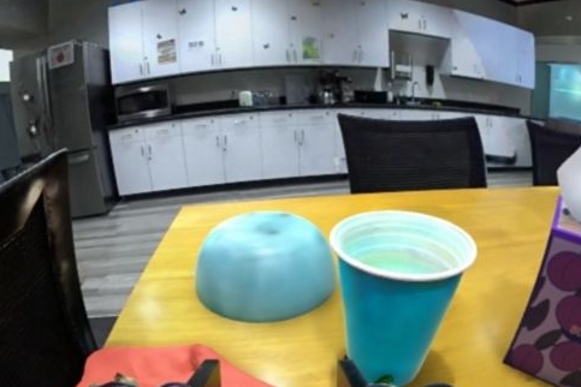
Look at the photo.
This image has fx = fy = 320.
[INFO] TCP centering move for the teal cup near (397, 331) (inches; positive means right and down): [+3, +0]
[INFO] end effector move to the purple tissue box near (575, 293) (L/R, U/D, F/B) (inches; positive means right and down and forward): [+8, -1, +1]
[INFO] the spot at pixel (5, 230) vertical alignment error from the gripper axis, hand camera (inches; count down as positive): -3
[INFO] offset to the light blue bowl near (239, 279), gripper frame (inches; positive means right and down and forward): [-2, -1, +6]
